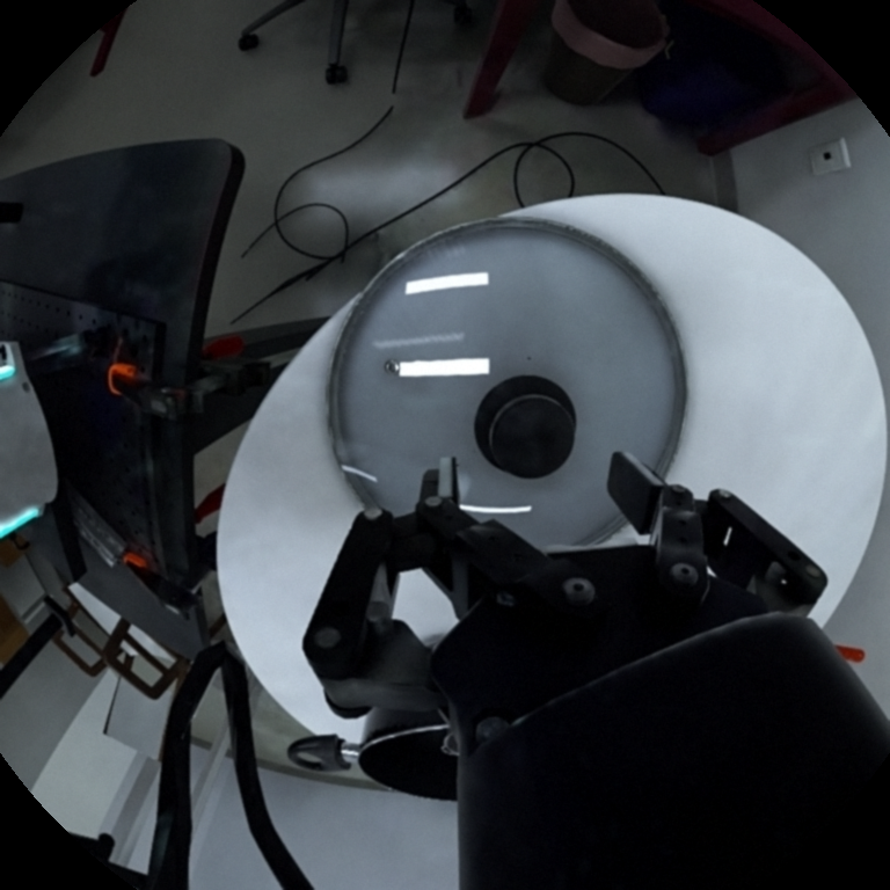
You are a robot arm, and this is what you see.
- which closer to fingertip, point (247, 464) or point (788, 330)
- That would be point (247, 464).
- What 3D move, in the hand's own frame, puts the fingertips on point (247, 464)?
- It's 19.3 cm left, 3.9 cm down and 8.3 cm forward.
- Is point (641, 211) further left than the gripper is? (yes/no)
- no
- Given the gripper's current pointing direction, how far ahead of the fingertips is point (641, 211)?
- 8.0 cm more.
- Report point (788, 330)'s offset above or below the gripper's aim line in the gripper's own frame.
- The up/down move of the end effector in its own frame that lines it up with point (788, 330) is 8.3 cm up.
